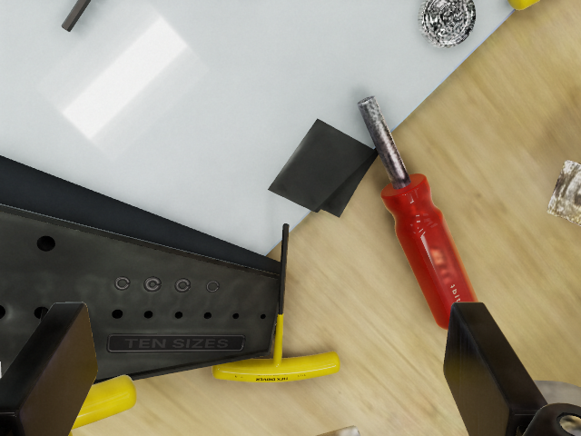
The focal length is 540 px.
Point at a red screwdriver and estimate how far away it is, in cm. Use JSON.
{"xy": [414, 192], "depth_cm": 30.1}
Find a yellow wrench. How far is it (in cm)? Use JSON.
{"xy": [302, 368], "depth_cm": 34.0}
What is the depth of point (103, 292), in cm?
28.8
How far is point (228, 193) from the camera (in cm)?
31.3
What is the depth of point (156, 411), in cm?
34.9
